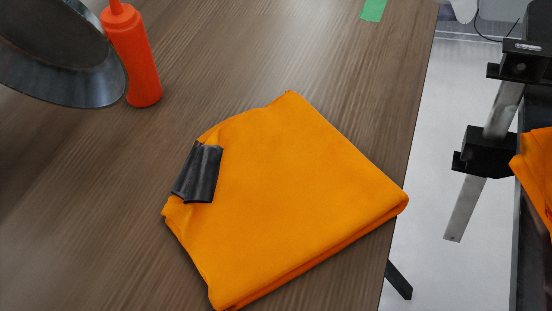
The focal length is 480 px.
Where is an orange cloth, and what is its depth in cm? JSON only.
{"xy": [246, 242], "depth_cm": 32.4}
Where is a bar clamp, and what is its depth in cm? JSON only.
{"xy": [490, 143], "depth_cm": 41.4}
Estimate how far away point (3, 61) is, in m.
0.35
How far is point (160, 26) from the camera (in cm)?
54.3
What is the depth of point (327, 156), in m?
0.37
